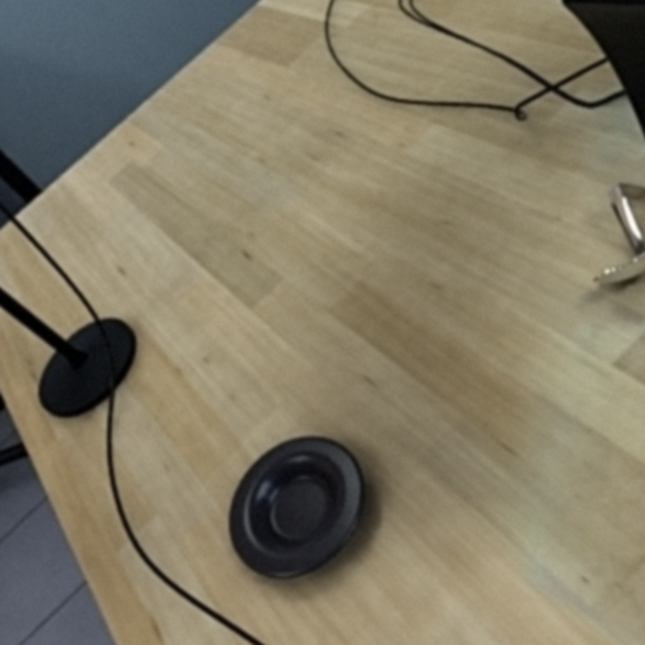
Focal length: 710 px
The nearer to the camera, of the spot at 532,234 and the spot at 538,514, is the spot at 538,514.
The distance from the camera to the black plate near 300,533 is fifty centimetres.
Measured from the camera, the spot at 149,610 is fifty-three centimetres away.
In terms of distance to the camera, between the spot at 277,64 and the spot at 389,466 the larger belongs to the spot at 277,64.
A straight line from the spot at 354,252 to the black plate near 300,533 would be twenty-eight centimetres long.
